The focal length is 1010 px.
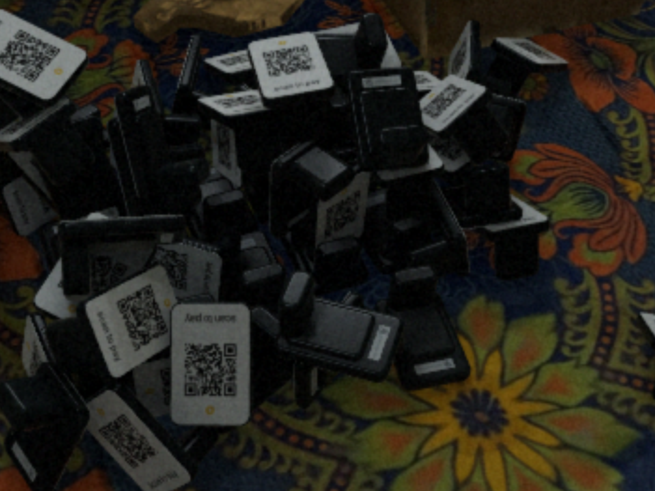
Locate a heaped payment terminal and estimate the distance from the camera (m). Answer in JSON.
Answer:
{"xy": [432, 335], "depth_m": 1.433}

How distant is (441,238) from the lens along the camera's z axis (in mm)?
1496

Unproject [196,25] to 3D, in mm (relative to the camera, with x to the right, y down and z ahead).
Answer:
(-239, -404, 1844)

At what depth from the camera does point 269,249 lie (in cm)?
152.3

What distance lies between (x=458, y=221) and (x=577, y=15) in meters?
0.660

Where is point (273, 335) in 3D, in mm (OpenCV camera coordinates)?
(-72, 118, 1342)

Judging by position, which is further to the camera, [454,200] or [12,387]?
[454,200]

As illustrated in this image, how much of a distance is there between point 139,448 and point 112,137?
17.17 inches

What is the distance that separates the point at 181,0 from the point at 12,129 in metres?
0.575

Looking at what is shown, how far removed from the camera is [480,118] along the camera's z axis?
149.0 centimetres

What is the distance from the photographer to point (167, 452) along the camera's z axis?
1.200m

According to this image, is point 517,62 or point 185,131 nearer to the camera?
point 185,131

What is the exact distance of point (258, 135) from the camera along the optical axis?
1436 mm

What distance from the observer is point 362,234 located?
61.18 inches

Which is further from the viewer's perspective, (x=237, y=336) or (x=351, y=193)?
(x=351, y=193)

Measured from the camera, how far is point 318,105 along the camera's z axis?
1369 mm

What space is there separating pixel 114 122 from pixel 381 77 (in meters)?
0.382

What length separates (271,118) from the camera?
143.5 centimetres
